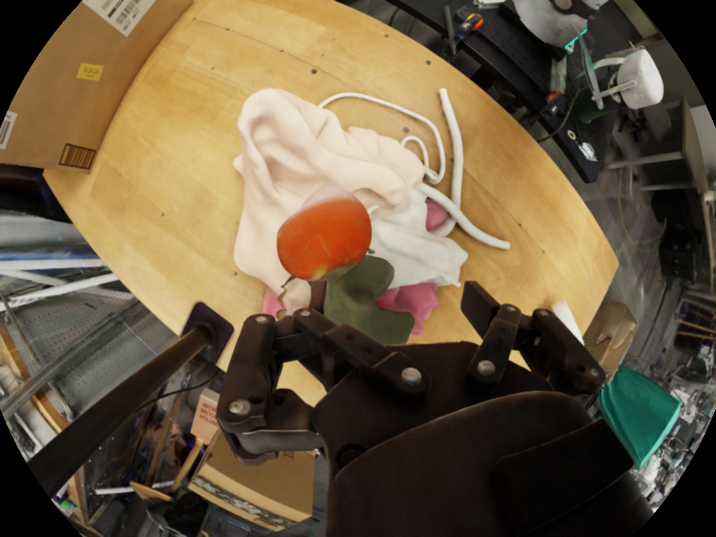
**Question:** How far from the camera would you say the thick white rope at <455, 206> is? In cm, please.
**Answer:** 31.2 centimeters.

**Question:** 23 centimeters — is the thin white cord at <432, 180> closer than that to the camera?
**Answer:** No.

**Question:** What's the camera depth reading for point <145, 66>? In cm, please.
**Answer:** 26.8 centimeters.

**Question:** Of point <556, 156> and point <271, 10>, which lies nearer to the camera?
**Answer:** Point <271, 10>.

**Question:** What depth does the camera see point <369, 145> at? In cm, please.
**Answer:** 27.8 centimeters.

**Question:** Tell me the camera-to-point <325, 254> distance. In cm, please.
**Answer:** 20.0 centimeters.

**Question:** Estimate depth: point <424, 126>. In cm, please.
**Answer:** 32.2 centimeters.

